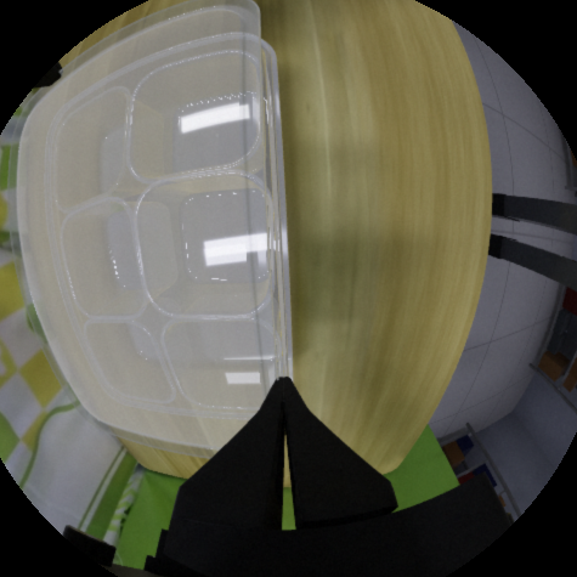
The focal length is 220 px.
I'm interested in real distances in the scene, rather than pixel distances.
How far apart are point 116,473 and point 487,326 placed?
195.7 centimetres

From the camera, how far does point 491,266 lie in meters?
0.968

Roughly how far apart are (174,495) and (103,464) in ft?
0.563

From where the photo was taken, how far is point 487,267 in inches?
38.18

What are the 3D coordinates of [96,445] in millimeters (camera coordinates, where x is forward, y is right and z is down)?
(235, -366, 297)

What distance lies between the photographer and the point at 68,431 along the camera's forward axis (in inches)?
7.06

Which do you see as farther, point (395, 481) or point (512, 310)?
point (512, 310)

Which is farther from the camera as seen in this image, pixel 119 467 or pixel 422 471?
pixel 422 471

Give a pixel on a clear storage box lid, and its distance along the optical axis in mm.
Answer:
(125, 147), 65 mm

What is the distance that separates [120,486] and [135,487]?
63 millimetres

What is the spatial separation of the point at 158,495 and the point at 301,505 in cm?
57.8

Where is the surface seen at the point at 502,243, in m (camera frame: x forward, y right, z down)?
(0.322, 0.465, -0.103)

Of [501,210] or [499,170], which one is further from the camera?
[499,170]

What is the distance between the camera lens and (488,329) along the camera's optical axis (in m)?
1.123

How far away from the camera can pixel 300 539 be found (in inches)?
0.81

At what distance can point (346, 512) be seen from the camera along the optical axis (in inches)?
0.98

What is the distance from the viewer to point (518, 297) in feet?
3.446

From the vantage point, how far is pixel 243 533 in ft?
0.070
